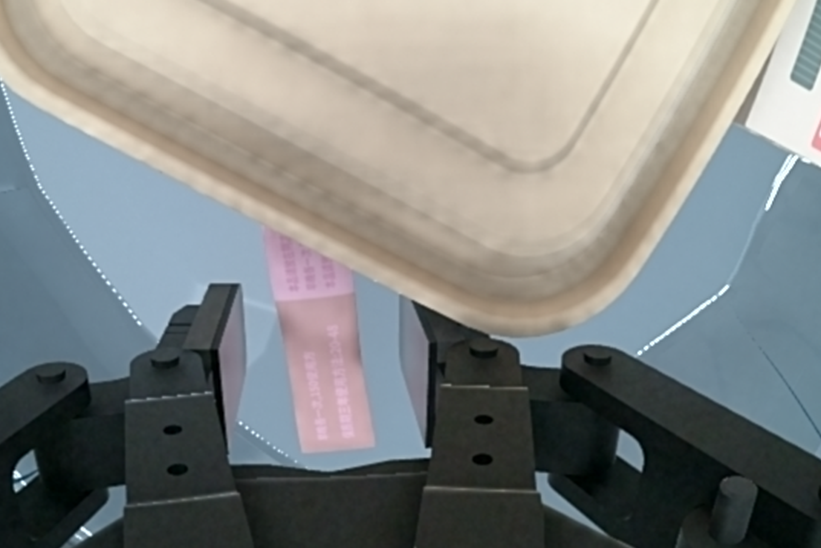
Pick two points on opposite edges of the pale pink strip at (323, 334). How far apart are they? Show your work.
True size: about 1.7 cm
Opposite edges: (282, 341), (357, 329)
Size in pixels = sqrt((357 - 282)^2 + (341 - 329)^2) = 76 px
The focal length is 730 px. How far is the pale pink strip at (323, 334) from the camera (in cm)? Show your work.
Depth = focal length * true size / size in pixels = 730 * 1.7 / 76 = 16.3 cm
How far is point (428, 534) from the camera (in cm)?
6.1
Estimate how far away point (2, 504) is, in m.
0.088
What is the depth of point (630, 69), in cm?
10.3
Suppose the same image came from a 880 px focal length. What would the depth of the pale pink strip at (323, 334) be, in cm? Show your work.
Depth = focal length * true size / size in pixels = 880 * 1.7 / 76 = 19.7 cm
